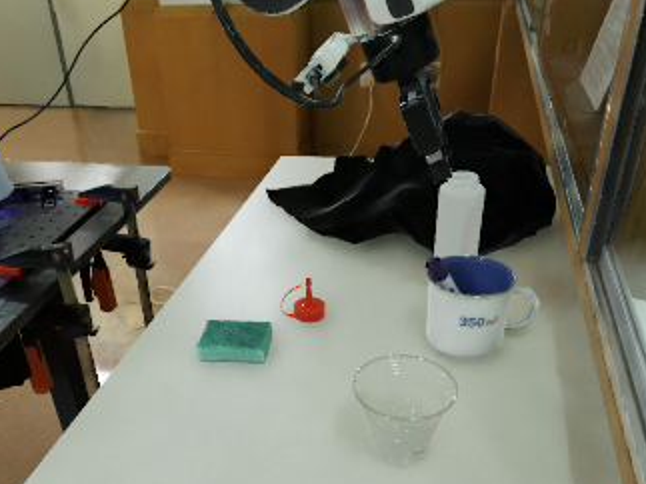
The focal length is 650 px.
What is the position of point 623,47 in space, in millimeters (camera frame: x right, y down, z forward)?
(287, -183, 673)

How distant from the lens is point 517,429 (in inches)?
25.14

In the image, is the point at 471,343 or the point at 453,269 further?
the point at 453,269

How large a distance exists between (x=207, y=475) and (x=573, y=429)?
36.0 cm

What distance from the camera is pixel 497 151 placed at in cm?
100.0

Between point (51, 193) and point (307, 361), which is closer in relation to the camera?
point (307, 361)

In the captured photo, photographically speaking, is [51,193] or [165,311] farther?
[51,193]

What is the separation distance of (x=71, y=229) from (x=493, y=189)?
0.607 m

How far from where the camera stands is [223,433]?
635 millimetres

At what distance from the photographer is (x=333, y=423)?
0.648 metres

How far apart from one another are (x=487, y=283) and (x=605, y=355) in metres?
0.219

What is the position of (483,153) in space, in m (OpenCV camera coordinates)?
(0.236, -0.127, 1.008)

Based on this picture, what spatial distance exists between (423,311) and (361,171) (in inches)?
14.34

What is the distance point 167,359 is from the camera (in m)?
0.751

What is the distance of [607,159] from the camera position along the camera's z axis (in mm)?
671

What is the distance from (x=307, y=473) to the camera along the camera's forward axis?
23.06 inches

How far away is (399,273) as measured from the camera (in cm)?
93.1
